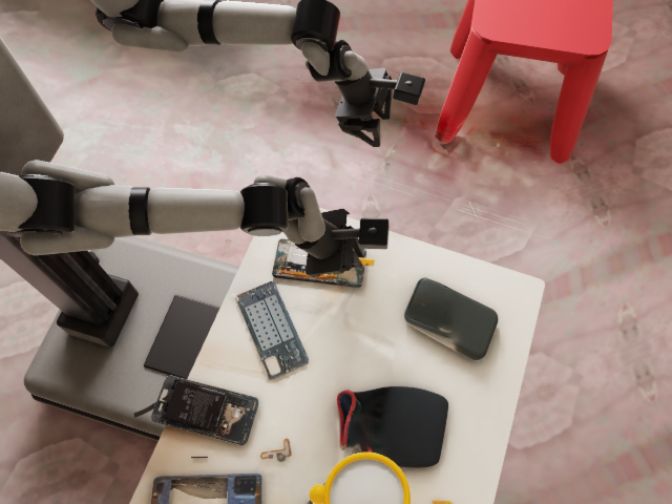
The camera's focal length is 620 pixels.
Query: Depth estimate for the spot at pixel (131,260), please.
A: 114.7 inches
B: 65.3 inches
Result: B
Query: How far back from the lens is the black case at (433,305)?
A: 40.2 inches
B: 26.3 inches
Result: A
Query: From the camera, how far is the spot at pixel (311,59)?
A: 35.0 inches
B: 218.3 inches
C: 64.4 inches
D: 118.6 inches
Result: A
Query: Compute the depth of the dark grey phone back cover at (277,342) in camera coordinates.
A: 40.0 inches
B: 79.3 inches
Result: A
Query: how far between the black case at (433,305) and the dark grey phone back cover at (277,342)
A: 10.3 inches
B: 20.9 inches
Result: A
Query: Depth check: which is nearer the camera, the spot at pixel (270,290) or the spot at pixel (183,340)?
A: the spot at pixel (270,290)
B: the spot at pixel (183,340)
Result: A
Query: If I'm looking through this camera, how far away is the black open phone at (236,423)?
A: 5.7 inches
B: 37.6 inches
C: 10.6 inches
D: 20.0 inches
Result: B
